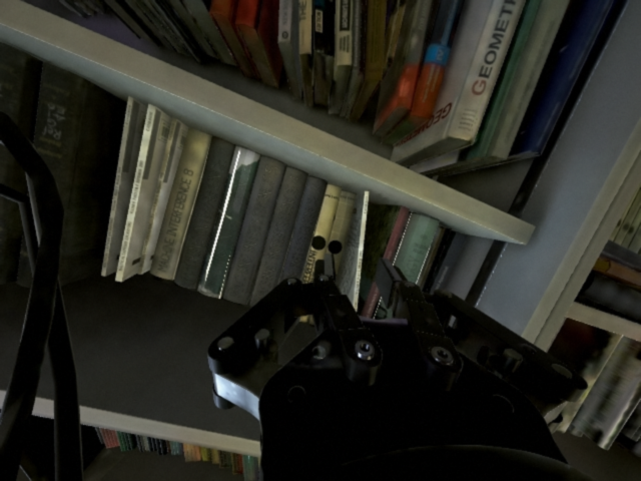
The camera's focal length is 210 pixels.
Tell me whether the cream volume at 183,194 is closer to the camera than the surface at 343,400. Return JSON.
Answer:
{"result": false}
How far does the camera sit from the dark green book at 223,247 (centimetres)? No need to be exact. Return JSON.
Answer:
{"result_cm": 35}
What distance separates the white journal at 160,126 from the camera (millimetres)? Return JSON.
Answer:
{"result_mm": 284}
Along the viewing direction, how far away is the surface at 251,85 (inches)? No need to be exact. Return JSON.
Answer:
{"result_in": 18}
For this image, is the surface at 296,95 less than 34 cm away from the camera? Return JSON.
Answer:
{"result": false}
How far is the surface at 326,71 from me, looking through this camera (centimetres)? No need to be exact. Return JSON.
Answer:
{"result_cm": 35}
